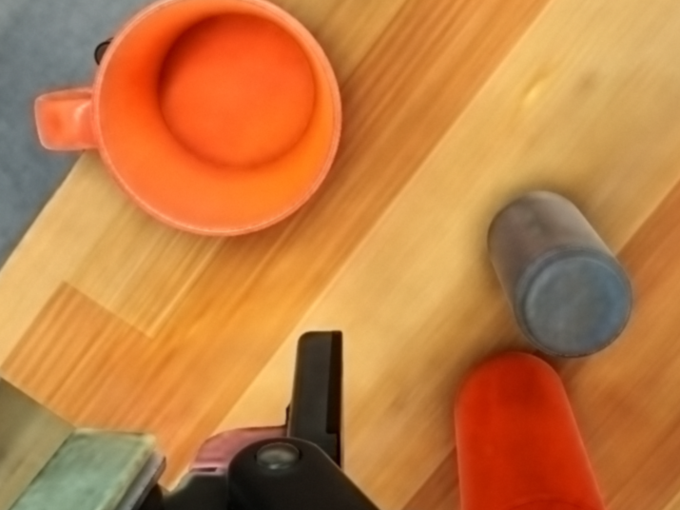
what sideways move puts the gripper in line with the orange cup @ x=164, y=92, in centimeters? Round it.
8 cm to the left.
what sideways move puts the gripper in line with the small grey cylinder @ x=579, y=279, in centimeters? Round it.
2 cm to the right.
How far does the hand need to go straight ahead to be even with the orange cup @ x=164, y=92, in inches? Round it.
5 in.
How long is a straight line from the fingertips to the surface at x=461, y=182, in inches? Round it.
5 in.
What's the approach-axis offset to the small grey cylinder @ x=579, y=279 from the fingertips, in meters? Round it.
0.06 m.
